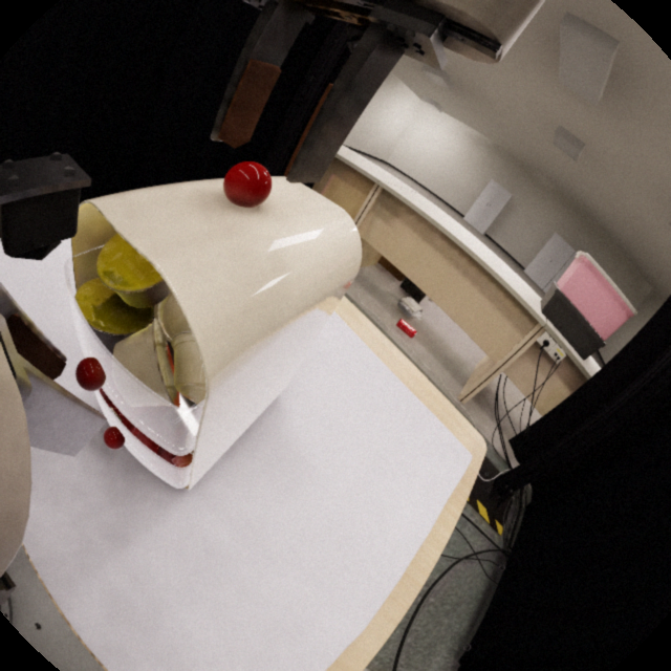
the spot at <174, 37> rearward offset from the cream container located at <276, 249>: 52 centimeters.
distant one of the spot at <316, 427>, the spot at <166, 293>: The spot at <316, 427>.
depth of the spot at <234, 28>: 79 centimeters.
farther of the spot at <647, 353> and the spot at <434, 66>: The spot at <647, 353>.
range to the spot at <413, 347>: 179 centimeters.
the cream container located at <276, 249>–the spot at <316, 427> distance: 24 centimeters.
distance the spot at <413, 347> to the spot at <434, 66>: 177 centimeters.
